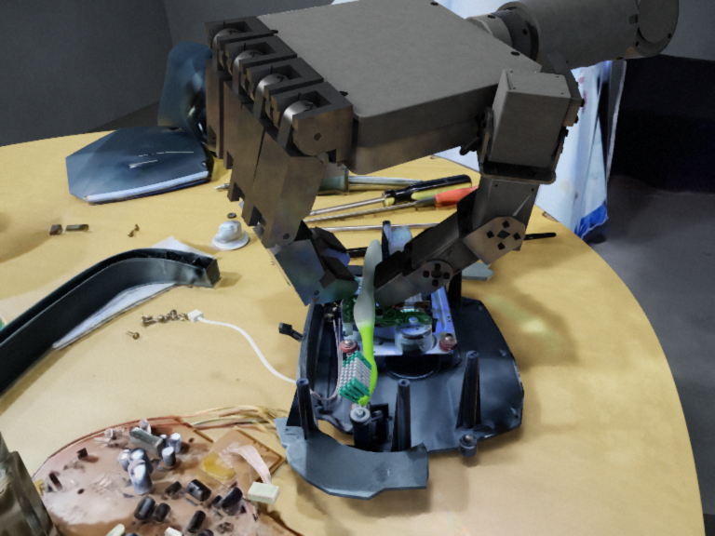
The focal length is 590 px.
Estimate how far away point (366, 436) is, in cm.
31.6
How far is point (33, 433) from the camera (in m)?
0.35
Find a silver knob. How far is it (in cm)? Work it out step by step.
Location: (223, 239)
Opposite edges: (212, 243), (242, 228)
Size in pixels = √((242 - 212)² + (243 - 228)²) = 34 px
True size ≈ 3.0 cm
Depth = focal length · true size / size in pixels = 590 · 3.0 / 34 = 52.1 cm
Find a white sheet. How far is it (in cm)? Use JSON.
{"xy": [109, 308], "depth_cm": 45.8}
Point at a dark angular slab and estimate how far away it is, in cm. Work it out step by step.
Location: (150, 148)
Opposite edges: (67, 174), (205, 145)
Size in pixels = √((205 - 67)² + (174 - 145)²) = 141 px
True size ≈ 16.3 cm
Depth = focal length · true size / size in pixels = 590 · 16.3 / 141 = 68.2 cm
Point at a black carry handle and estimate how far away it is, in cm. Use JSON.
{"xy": [39, 328], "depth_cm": 41.0}
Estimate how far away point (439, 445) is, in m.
0.32
